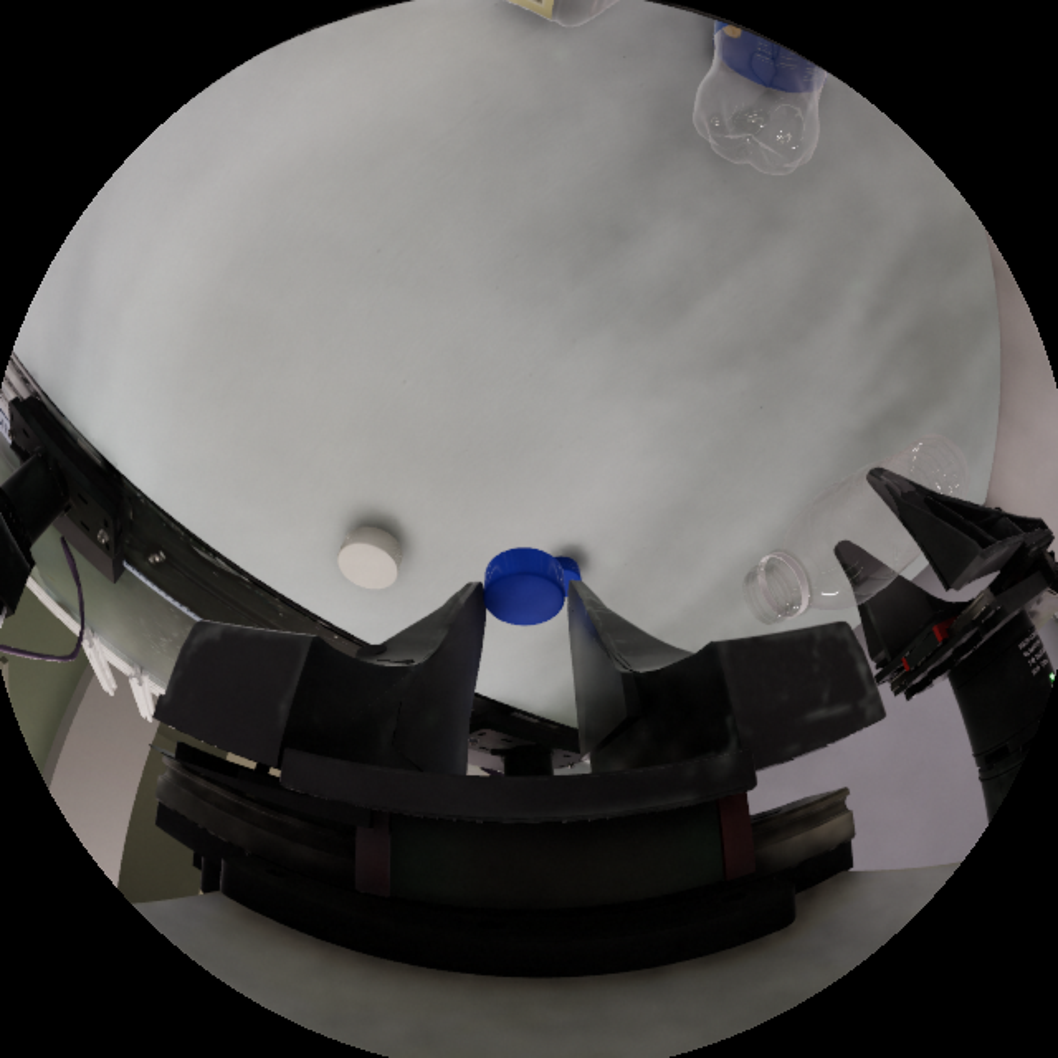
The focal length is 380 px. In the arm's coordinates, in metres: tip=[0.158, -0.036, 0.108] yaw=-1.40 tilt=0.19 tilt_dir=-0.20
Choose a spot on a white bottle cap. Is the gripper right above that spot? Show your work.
White bottle cap: pixel (374, 548)
Where the gripper would land: (515, 461)
Offset right in the image ≈ -0.089 m
Offset up in the image ≈ -0.045 m
Image right, in the arm's axes = (cos(yaw), sin(yaw)) = (cos(-1.40), sin(-1.40)) = (0.170, -0.985)
Image up, in the arm's axes = (-sin(yaw), cos(yaw)) = (0.985, 0.170)
Move = offset right · image right + offset up · image up = -0.089 · (0.170, -0.985) + (-0.045) · (0.985, 0.170) = (-0.059, 0.080) m
Goal = tip + move = (0.158, -0.036) + (-0.059, 0.080) = (0.099, 0.044) m
Length of the move = √((-0.059)² + 0.080²) = 0.099 m
Lined up (within 0.02 m)? 0.099 ≥ 0.02, so no
